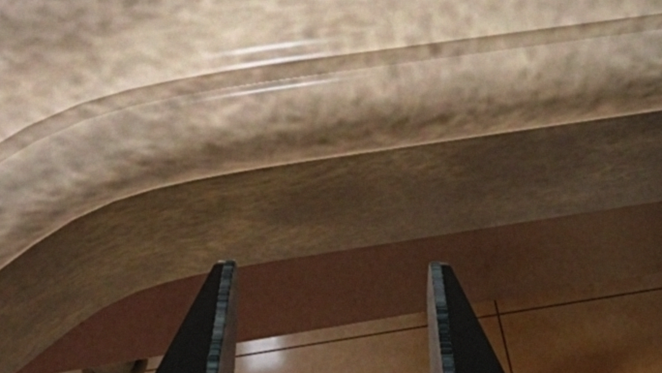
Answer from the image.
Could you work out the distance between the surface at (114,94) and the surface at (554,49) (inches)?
4.2in
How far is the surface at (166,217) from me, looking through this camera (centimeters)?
39.8cm
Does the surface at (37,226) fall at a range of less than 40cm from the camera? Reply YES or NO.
YES
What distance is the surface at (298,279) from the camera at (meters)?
0.721m
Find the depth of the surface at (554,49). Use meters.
0.276m
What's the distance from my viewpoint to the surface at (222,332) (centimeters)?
11.7cm
